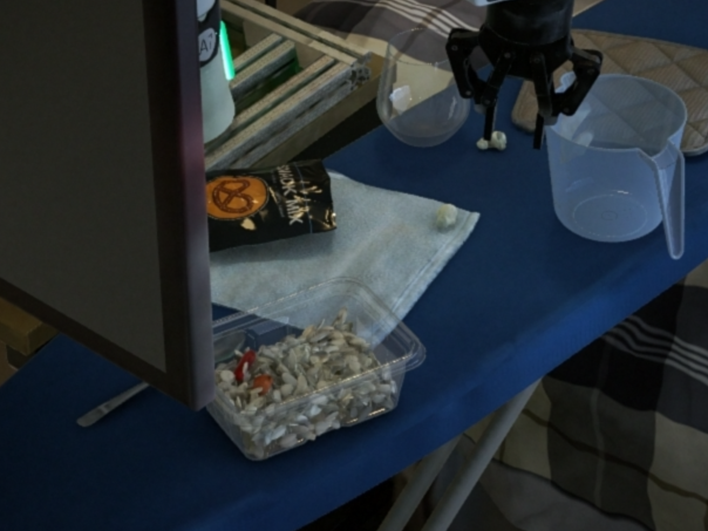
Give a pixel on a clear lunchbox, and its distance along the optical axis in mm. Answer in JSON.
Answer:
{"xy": [366, 322], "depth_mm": 2068}

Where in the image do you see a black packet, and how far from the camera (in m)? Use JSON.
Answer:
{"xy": [243, 213], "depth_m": 2.230}

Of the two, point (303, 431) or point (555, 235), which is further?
point (555, 235)

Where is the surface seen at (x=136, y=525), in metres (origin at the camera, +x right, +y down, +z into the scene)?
(-0.177, 0.212, 1.930)

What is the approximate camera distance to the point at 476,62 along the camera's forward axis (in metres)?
2.798

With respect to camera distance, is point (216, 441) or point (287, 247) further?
point (287, 247)

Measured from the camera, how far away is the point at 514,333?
2129mm

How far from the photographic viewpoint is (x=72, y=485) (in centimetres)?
197.0

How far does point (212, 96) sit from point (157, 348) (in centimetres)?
121.2

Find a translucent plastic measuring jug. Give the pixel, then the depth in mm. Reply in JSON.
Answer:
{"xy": [625, 162], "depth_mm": 2158}

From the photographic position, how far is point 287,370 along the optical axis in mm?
2030

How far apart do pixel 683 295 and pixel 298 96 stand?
475 millimetres

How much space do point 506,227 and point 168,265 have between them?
3.558ft

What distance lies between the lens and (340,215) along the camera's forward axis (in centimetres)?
227.7

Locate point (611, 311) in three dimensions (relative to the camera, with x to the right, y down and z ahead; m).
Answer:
(0.238, 0.042, 2.195)

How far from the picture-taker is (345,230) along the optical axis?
225.5 cm

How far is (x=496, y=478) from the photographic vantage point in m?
2.858

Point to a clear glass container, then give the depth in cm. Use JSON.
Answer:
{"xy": [414, 110], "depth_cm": 232.9}

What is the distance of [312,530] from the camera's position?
299.0 centimetres

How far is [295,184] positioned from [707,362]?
0.583 m

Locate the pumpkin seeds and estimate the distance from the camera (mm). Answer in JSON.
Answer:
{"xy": [308, 378], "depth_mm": 2027}

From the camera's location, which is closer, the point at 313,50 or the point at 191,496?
the point at 191,496
